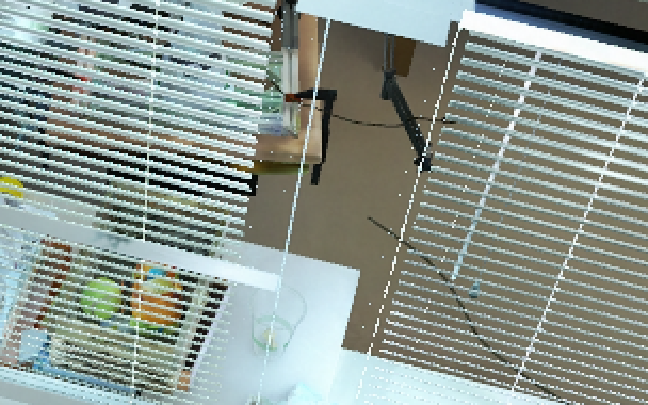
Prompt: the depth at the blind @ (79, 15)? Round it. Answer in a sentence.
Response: Its depth is about 142 centimeters.

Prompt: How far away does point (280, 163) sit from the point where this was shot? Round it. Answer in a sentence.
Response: The depth is 299 centimeters.

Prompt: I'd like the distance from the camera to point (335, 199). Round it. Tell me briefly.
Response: Somewhere near 395 centimeters.

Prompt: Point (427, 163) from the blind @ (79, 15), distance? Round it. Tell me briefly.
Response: 139 centimeters

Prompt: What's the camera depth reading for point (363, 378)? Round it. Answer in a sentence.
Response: The depth is 240 centimeters.

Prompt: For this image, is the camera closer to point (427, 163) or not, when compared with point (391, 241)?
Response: yes

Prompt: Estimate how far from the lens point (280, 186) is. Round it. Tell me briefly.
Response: 395 centimeters from the camera.

